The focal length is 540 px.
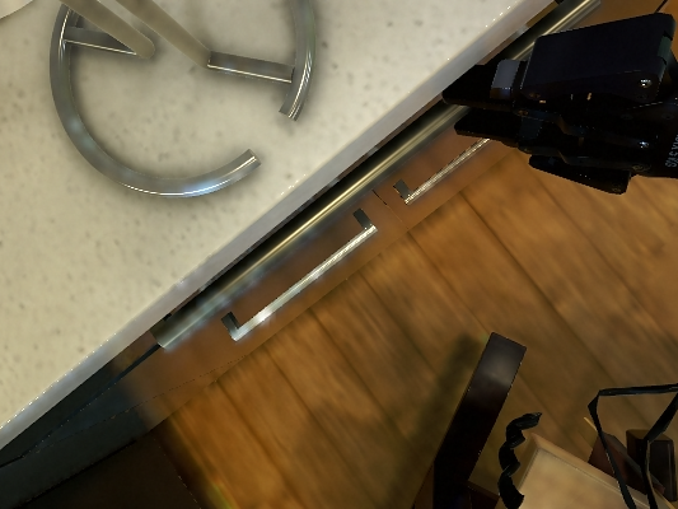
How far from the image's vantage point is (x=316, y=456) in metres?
1.183

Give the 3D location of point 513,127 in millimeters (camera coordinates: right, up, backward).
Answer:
(100, 73, -312)

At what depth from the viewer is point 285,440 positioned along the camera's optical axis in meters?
1.196

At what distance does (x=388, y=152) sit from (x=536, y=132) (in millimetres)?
84

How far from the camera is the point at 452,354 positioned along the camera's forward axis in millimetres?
1133

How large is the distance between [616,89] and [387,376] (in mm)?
985

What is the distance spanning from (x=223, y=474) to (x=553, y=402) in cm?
73.6

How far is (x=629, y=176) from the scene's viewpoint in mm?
311

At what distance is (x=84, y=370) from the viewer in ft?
0.966

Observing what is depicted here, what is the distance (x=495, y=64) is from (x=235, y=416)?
42.42 inches

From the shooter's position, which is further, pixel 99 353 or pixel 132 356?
pixel 132 356

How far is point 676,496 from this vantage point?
1.470ft

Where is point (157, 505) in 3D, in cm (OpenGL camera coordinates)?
(-33.8, -46.7, -99.8)

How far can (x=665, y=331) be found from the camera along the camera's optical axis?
3.477ft

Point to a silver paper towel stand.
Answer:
(130, 41)

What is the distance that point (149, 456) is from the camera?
42.02 inches

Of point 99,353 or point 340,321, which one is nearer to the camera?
point 99,353

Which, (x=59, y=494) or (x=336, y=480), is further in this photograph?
(x=336, y=480)
